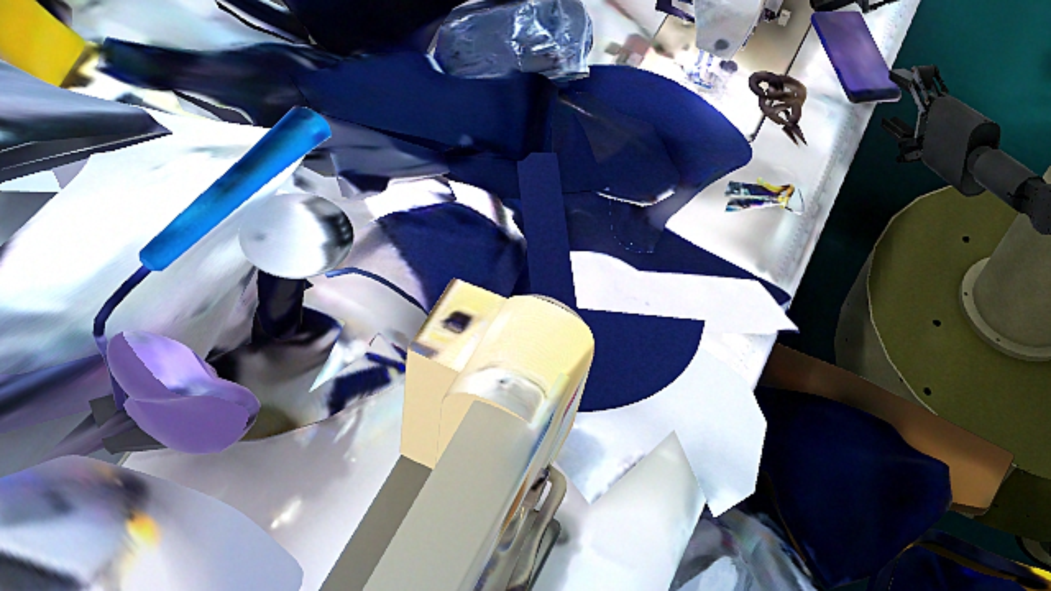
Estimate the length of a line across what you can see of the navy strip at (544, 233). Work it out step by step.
Actual span ≈ 4.9 cm
Edges: (525, 236), (566, 231)
Span in the image = √((566 − 525)² + (236 − 231)²) = 41 px
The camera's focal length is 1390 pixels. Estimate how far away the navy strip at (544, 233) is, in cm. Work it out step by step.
Distance from the camera = focal length × actual span ÷ span in the image = 1390 × 4.9 ÷ 41 = 166.1 cm
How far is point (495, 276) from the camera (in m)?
1.554
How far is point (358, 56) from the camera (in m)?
1.746
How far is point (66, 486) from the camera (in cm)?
127.0
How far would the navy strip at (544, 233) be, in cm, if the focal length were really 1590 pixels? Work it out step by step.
Distance from the camera = focal length × actual span ÷ span in the image = 1590 × 4.9 ÷ 41 = 190.0 cm
